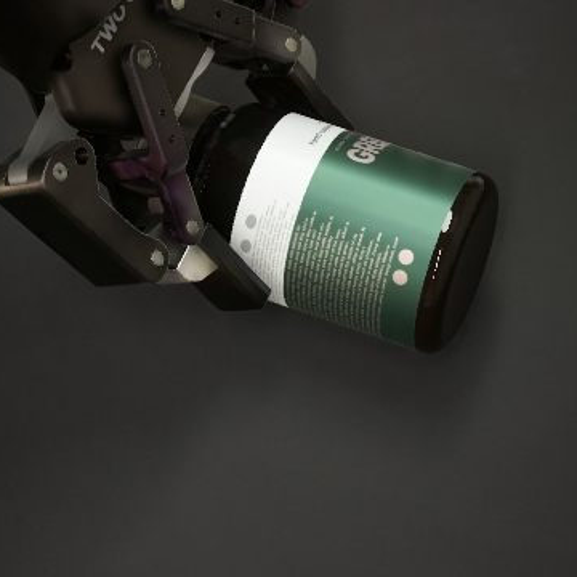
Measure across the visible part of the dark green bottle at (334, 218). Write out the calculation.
True size: about 6.3 cm
Opposite edges: (303, 312), (362, 134)
Size in pixels = sqrt((362 - 303)^2 + (312 - 134)^2) = 188 px
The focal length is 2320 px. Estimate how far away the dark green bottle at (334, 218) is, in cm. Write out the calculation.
Depth = focal length * true size / size in pixels = 2320 * 6.3 / 188 = 77.7 cm
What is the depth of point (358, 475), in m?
0.782
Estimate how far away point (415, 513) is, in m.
0.774
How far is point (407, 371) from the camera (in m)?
0.802
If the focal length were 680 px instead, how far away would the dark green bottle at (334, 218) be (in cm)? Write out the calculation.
Depth = focal length * true size / size in pixels = 680 * 6.3 / 188 = 22.8 cm
